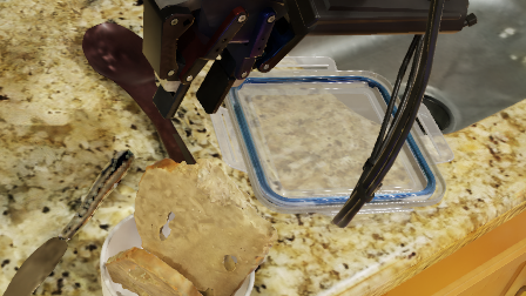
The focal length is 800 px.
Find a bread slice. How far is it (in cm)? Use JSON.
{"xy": [218, 222], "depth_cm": 53.1}
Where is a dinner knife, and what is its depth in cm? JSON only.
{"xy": [113, 176], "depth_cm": 66.6}
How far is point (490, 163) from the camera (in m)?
0.757
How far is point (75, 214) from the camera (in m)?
0.635
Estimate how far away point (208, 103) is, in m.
0.590
